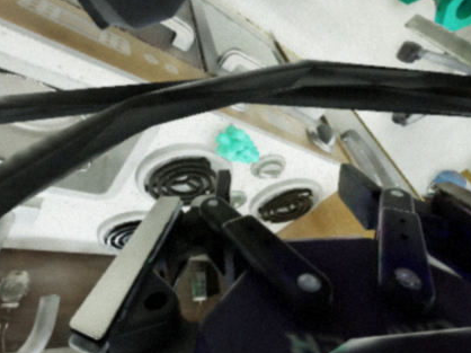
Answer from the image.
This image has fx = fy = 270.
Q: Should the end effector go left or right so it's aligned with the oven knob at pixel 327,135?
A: right
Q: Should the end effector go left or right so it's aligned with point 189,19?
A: left
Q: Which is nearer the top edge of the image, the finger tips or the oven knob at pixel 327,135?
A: The oven knob at pixel 327,135.
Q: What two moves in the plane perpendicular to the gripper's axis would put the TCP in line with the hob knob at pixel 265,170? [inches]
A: right: 0.7; down: 3.3
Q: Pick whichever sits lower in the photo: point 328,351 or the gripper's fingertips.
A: Point 328,351.
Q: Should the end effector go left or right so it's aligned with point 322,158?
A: right
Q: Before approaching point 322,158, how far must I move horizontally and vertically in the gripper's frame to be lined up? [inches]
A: right: 4.5; down: 3.2
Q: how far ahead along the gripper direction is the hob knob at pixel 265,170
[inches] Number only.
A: 7.9
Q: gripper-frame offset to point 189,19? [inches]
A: left: 4.1; up: 5.2; forward: 15.4
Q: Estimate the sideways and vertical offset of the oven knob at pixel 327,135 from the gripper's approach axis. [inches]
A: right: 5.1; down: 2.1
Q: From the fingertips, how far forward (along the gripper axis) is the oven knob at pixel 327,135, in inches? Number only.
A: 10.8
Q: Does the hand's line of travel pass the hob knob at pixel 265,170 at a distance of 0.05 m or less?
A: No.
